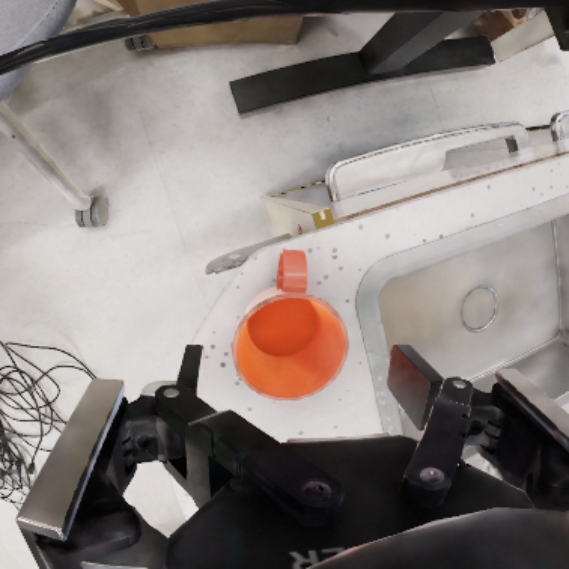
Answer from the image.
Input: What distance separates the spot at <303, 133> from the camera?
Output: 73.5cm
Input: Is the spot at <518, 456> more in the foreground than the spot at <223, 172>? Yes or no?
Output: yes
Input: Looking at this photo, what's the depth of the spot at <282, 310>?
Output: 22.4cm
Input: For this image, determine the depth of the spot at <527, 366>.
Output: 32.6cm
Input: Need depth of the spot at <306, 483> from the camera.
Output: 7.0cm
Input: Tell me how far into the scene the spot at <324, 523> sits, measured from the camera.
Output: 6.5cm
